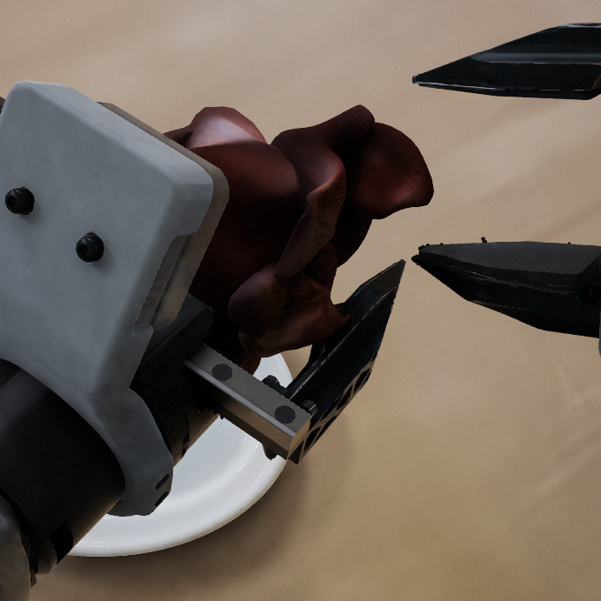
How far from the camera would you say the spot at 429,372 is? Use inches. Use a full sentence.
Measured from the camera, the spot at 429,372 is 15.8 in away.

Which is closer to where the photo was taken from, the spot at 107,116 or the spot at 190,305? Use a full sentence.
When the spot at 107,116 and the spot at 190,305 are compared by distance to the camera, the closer is the spot at 107,116.

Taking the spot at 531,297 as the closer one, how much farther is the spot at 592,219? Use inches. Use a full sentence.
The extra depth of the spot at 592,219 over the spot at 531,297 is 7.1 in.

